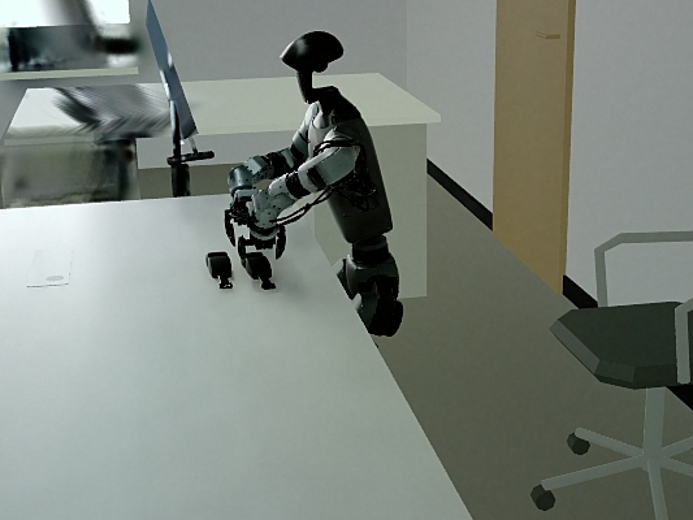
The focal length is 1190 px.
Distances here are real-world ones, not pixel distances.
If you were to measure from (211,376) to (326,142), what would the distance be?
592 millimetres

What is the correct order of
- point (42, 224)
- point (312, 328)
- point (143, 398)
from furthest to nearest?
1. point (42, 224)
2. point (312, 328)
3. point (143, 398)

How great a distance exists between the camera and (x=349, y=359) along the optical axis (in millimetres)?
2198

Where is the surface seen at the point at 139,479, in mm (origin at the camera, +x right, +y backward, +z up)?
(-306, -1762, -325)

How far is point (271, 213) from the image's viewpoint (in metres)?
2.490

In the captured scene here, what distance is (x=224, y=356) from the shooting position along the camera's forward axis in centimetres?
222.3

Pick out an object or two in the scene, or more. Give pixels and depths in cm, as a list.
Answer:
- white rectangular panel [50, 267]: 277.9 cm
- black seat belt buckle [255, 272]: 265.3 cm

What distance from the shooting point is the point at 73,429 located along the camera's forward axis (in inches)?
76.02

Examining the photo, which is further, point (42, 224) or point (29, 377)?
point (42, 224)

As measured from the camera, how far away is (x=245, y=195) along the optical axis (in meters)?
2.730

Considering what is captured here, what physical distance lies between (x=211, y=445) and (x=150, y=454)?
3.77 inches

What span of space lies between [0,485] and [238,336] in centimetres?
67.3

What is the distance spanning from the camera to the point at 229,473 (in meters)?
1.773

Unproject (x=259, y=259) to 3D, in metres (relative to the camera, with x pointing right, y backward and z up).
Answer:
(-0.198, -2.700, 0.001)

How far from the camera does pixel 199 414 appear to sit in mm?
1980

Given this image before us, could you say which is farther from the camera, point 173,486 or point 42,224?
point 42,224

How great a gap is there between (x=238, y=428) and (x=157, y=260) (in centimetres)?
97.4

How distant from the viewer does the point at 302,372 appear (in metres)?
2.143
